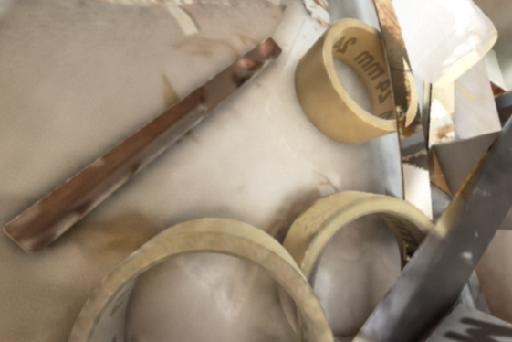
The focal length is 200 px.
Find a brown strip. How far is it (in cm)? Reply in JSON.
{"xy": [69, 201], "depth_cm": 9.7}
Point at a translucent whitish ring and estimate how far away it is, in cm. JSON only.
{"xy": [430, 21], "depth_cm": 23.0}
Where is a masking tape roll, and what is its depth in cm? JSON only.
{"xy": [327, 219], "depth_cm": 11.2}
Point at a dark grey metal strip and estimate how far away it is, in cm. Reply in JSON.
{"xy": [398, 332], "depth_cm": 10.4}
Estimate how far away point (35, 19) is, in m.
0.123
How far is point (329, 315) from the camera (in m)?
0.139
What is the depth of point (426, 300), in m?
0.112
